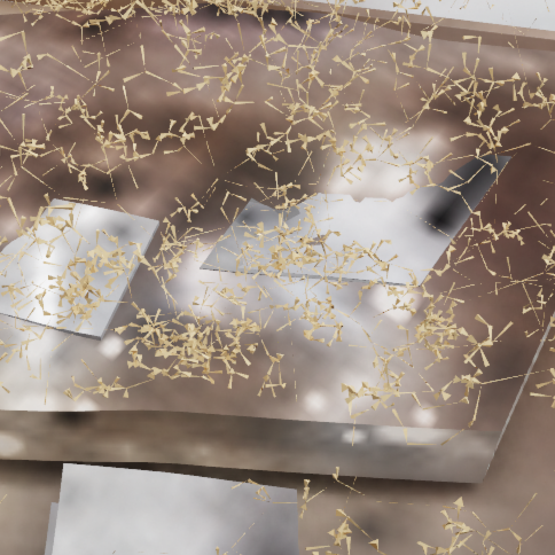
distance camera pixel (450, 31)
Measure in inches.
14.9 inches.
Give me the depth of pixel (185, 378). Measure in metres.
0.245 metres.
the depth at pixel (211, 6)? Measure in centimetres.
32.8 centimetres.
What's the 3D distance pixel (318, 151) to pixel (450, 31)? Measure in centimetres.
10.9 centimetres.
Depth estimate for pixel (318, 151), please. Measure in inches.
11.7 inches.
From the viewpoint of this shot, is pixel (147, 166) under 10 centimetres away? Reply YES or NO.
NO.
